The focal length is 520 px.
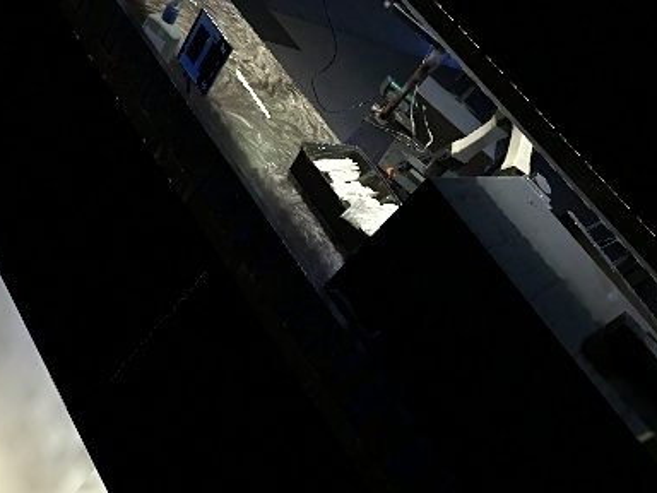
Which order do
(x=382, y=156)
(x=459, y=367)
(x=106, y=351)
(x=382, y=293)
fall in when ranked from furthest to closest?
(x=382, y=156)
(x=106, y=351)
(x=382, y=293)
(x=459, y=367)

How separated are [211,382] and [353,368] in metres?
0.38

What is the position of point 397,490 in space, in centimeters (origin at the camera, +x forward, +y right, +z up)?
(83.0, 11.1, -38.9)

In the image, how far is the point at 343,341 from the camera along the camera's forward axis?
0.86m

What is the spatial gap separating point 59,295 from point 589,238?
53.25 inches

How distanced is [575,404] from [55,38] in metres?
1.32

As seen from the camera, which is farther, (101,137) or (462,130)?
(462,130)

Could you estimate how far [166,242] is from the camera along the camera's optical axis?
1.11 m

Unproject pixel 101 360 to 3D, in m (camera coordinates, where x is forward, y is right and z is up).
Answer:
(1.353, -0.569, -0.286)

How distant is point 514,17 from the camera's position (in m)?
0.62

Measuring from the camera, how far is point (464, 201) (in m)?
0.86

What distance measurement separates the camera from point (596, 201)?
1.931 feet

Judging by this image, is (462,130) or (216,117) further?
(462,130)

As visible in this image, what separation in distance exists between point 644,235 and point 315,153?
2.792 ft

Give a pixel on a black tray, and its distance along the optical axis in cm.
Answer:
[305,177], 124.1 cm

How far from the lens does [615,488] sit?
0.70 m

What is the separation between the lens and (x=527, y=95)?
2.032 feet

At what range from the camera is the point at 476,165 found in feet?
7.61
